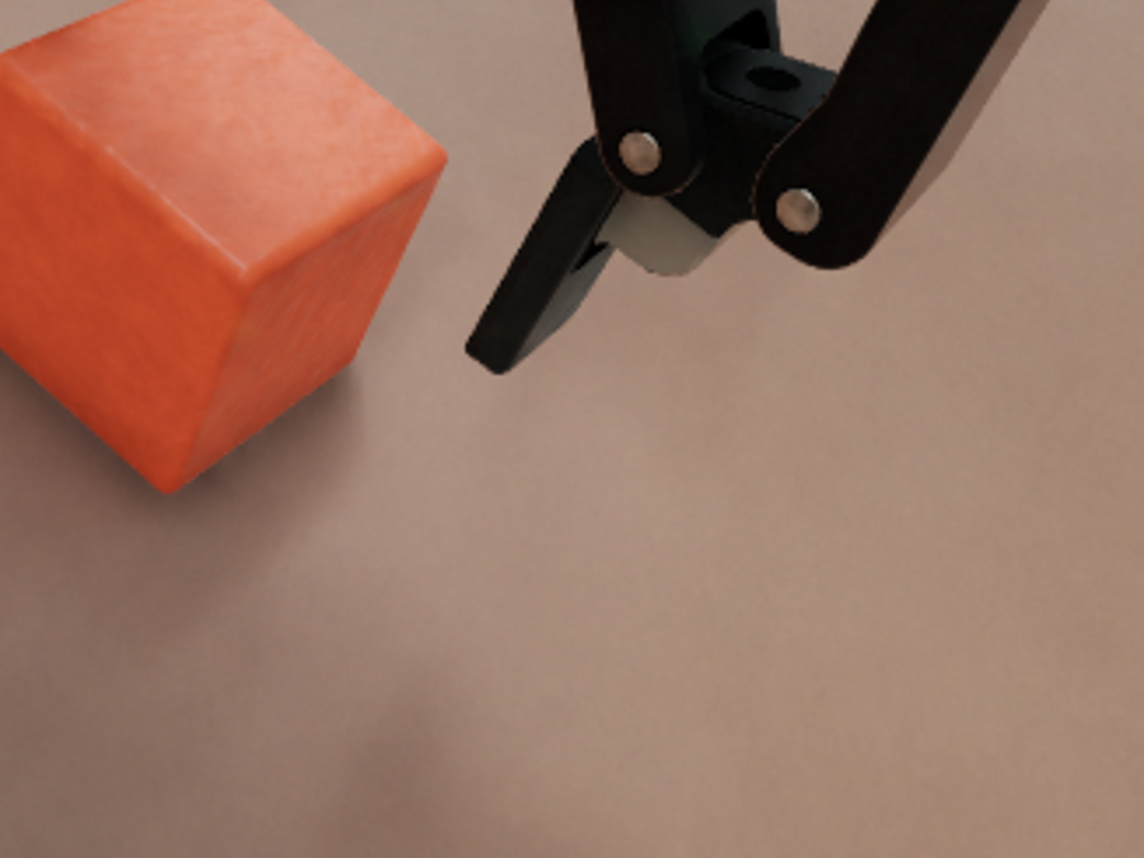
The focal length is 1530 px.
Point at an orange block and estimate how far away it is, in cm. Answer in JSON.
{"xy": [173, 316], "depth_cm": 21.7}
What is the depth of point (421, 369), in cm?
28.0
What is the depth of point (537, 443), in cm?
28.0
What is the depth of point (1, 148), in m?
0.22
